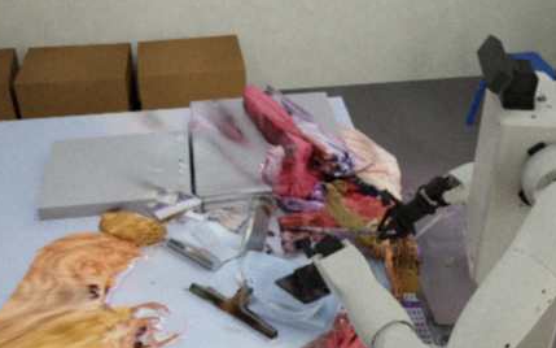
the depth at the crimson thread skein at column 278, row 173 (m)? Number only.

2.25

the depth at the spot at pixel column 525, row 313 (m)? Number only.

1.27

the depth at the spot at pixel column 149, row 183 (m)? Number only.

2.38

